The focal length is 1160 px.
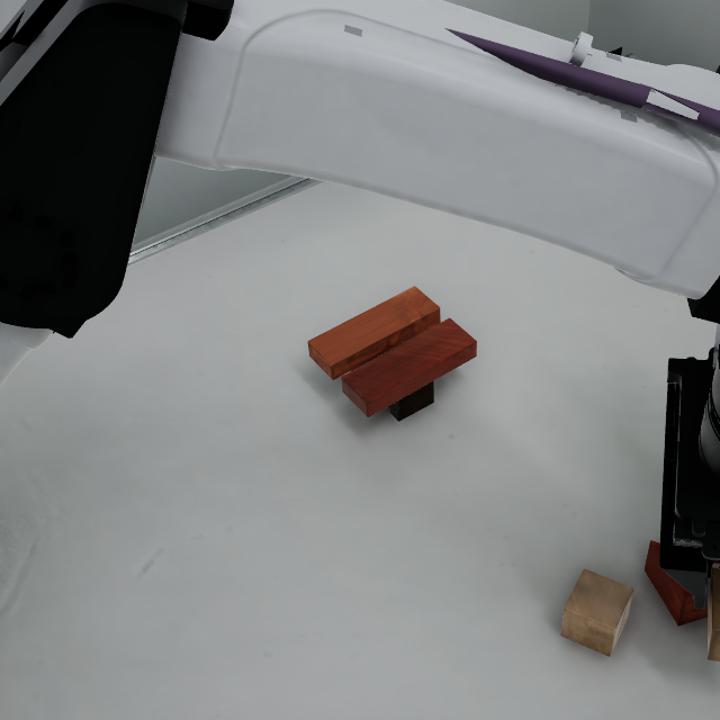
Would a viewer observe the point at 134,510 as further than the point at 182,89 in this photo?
Yes

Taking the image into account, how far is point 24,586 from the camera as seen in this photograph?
2.261ft

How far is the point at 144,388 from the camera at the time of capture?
0.798m

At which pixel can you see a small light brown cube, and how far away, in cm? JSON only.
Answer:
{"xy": [591, 612], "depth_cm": 62.2}

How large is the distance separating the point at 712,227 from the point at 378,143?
105 mm

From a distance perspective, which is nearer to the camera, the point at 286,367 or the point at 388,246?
the point at 286,367

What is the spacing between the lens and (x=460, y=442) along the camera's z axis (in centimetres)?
74.9

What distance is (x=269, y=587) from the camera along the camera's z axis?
2.228ft

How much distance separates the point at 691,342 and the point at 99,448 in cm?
40.9

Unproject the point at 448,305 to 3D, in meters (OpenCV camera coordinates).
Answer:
(0.064, -0.040, 0.841)

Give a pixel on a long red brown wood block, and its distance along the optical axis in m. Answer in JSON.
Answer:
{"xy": [425, 362], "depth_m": 0.739}

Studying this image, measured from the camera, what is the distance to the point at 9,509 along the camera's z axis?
0.731m

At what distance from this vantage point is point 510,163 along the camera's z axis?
13.65 inches

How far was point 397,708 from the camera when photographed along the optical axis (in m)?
0.621

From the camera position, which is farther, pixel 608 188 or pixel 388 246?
pixel 388 246

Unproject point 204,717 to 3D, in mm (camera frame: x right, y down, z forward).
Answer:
(-84, 193, 624)

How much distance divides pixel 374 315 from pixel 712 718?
1.066 feet

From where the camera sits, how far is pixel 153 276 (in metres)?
0.881

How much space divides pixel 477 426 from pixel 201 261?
10.52 inches
